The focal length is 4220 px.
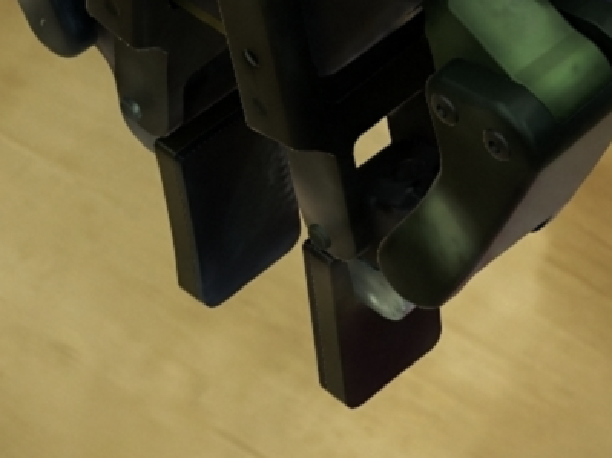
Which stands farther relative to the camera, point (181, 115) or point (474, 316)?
point (474, 316)

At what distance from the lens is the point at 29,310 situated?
2.877 feet

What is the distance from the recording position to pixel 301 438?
0.864m

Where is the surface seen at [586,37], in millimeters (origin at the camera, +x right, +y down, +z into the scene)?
(39, -26, 580)

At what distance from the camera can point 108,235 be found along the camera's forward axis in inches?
34.91

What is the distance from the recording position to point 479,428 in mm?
867

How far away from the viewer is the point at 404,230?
61.0 centimetres

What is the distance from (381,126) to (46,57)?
7.4cm

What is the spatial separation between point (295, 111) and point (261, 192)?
7.1 cm

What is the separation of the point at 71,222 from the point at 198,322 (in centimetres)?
3.6

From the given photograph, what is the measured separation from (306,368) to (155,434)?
3.5 cm

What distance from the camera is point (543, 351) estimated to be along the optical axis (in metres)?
0.876

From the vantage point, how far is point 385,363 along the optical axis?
2.185 feet

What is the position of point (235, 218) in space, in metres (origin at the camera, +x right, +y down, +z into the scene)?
(-0.011, -0.002, 0.675)

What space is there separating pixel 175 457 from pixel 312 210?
0.235 meters

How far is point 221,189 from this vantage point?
66.8 cm

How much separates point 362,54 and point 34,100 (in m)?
0.291

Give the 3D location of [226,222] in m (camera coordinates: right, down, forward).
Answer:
(-0.013, -0.001, 0.673)

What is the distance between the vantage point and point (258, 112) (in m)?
0.612
